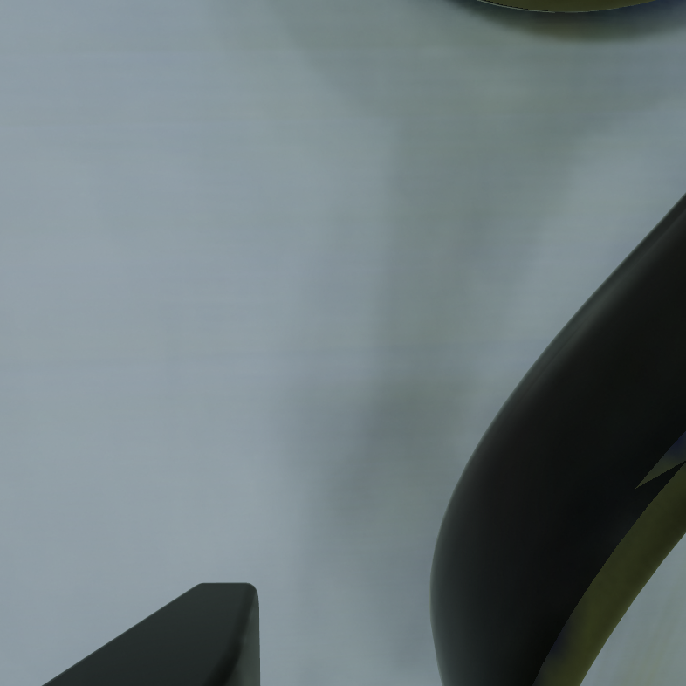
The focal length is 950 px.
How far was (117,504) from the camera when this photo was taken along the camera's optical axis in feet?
0.451

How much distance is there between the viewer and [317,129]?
103mm

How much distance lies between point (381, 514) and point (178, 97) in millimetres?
73

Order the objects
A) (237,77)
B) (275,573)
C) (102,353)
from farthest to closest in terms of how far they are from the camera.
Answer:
(275,573), (102,353), (237,77)

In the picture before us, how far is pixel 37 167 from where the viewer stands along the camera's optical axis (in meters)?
0.103

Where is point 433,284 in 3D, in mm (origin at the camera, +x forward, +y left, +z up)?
(119, -11, 7)

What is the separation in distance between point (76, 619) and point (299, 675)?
0.138 feet

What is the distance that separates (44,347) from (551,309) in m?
0.064

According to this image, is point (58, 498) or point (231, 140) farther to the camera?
point (58, 498)

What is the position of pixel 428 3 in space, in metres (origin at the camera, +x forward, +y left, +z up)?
(0.096, -0.009, 0.034)

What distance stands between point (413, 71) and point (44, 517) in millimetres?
83

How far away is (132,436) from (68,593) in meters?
0.036

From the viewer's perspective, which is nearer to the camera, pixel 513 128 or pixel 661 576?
pixel 513 128

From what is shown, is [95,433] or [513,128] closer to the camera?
[513,128]

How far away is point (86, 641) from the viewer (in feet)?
0.517

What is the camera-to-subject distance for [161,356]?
0.397 feet

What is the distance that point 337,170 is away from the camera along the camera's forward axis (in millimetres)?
107

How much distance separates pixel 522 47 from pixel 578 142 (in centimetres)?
1.4

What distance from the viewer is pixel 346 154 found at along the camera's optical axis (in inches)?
4.17

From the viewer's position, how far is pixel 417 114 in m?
0.104

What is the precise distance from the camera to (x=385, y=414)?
0.132 m

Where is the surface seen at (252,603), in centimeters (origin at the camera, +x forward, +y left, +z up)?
(6.0, 0.6, -1.7)

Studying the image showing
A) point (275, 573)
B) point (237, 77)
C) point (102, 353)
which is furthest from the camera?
point (275, 573)
